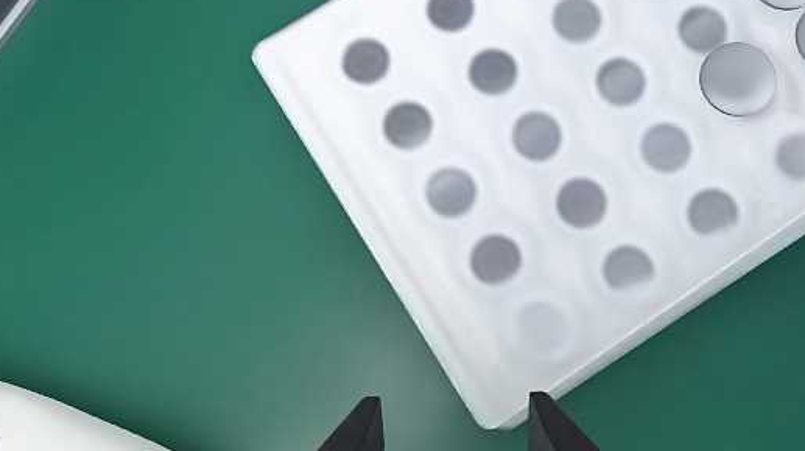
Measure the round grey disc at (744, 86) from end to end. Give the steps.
Real size ≈ 2.0 cm
Edge pixels: (710, 52), (764, 106)
Size in pixels = √((764 - 710)² + (106 - 52)²) = 76 px
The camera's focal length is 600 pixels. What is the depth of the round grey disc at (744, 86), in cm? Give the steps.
Depth = focal length · real size / size in pixels = 600 · 2.0 / 76 = 15.8 cm
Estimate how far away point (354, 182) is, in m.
0.156
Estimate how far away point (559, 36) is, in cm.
16.1
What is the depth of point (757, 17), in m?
0.162
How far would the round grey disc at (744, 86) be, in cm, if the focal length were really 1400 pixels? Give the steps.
Depth = focal length · real size / size in pixels = 1400 · 2.0 / 76 = 36.8 cm
